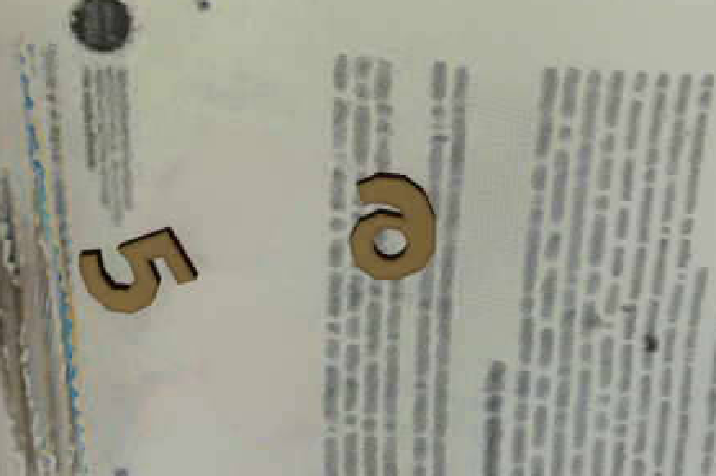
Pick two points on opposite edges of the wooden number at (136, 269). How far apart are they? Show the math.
Real size: about 1.0 cm
Opposite edges: (123, 242), (152, 300)
Apparent size = sqrt((152 - 123)^2 + (300 - 242)^2) = 65 px
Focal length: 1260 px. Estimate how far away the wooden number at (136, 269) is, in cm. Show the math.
Depth = focal length * real size / apparent size = 1260 * 1.0 / 65 = 19.4 cm
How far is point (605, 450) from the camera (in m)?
0.209
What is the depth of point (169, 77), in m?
0.184
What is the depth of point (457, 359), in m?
0.202
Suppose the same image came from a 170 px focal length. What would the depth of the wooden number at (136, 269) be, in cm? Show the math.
Depth = focal length * real size / apparent size = 170 * 1.0 / 65 = 2.6 cm
